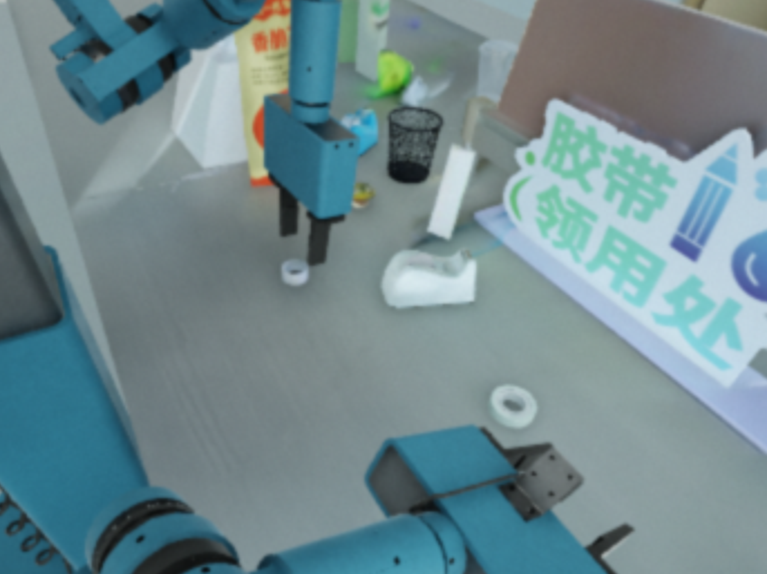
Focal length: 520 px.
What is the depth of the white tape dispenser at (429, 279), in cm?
66.5
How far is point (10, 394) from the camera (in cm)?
49.7
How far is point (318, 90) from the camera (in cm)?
52.1
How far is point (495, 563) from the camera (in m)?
0.281
